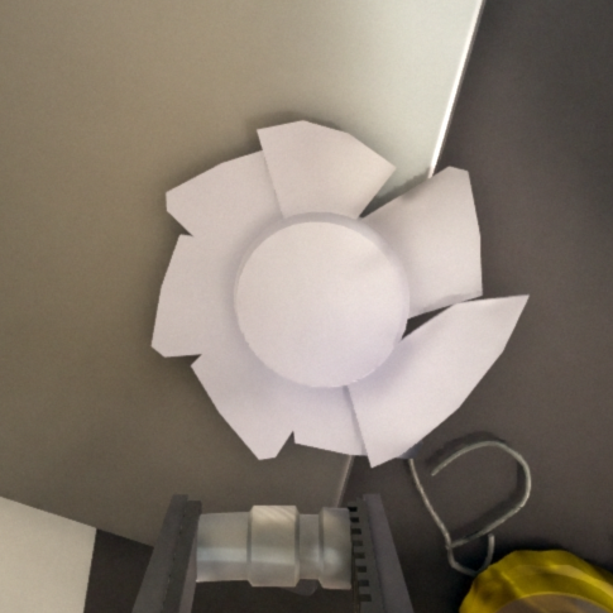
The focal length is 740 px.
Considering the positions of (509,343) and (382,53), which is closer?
(382,53)

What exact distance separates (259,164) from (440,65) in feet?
0.170

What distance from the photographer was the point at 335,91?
190 mm

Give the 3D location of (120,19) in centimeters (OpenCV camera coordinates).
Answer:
(-5.0, -7.7, 19.5)

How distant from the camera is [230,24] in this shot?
0.626 ft

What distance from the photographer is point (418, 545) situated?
0.238 metres

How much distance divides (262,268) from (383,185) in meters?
0.038

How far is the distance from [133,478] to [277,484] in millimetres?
45

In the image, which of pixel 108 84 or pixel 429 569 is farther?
pixel 429 569

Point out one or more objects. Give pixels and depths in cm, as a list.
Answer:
- stepped metal cylinder (295, 549): 15.7 cm
- silver bent wire (436, 518): 23.0 cm
- yellow ribbed cone (515, 571): 22.4 cm
- white impeller (311, 266): 19.0 cm

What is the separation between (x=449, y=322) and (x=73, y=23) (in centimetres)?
12.9

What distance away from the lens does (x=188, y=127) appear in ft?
0.653

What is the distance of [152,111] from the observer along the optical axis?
0.200 meters

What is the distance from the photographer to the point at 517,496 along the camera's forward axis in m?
0.229

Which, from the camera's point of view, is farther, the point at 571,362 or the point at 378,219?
the point at 571,362

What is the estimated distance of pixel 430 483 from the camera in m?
0.232

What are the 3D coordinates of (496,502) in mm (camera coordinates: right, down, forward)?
(58, 60, 231)

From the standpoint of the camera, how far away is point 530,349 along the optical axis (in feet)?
0.714
